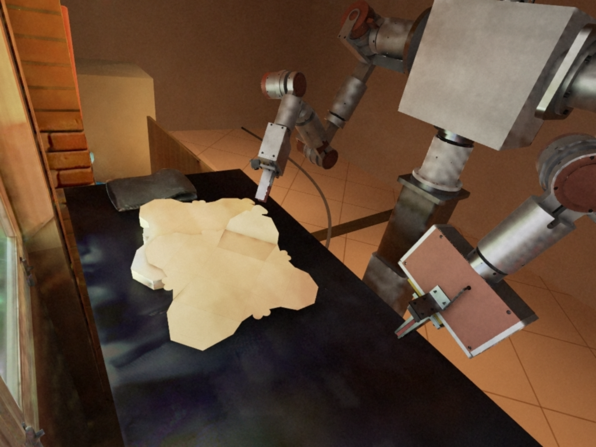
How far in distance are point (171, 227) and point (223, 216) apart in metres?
0.133

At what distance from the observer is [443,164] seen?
82.4cm

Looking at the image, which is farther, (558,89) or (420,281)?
(558,89)

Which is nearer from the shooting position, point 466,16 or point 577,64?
point 577,64

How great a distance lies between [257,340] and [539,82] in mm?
733

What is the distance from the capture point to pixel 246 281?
2.176ft

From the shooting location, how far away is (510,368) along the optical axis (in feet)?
6.161

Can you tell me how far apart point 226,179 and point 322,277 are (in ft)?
1.765

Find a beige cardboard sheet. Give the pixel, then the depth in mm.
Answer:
(216, 282), 647 mm

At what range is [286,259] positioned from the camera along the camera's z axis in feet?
2.432

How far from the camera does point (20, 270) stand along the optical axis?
696mm

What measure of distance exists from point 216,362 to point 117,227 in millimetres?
460

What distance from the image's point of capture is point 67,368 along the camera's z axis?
1088 mm

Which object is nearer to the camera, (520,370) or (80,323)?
(80,323)

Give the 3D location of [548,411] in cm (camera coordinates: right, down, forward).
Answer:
(132.2, 99.3, 168.6)

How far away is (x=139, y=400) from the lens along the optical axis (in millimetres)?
473

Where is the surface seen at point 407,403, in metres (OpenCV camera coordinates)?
(0.186, 0.306, 0.543)

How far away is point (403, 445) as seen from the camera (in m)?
0.485

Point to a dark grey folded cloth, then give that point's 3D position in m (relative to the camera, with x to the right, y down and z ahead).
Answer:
(163, 183), at (-0.412, -0.122, 0.977)
